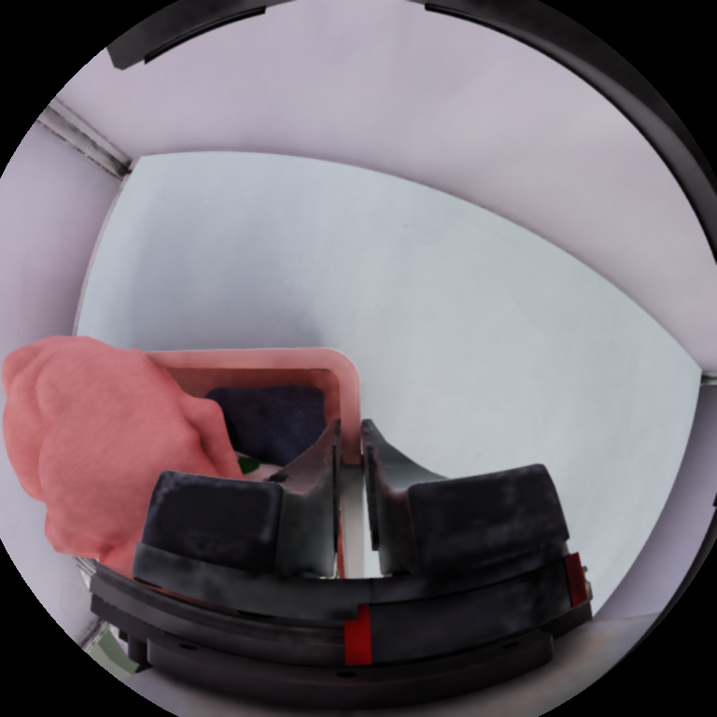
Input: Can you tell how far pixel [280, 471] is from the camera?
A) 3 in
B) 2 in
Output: A)
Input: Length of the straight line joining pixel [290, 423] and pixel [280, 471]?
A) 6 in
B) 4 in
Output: B)
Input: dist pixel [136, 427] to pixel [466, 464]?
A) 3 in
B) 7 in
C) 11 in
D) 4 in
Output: C)
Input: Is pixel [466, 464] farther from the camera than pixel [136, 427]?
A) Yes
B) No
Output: A)
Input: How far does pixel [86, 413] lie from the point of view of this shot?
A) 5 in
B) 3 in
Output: B)
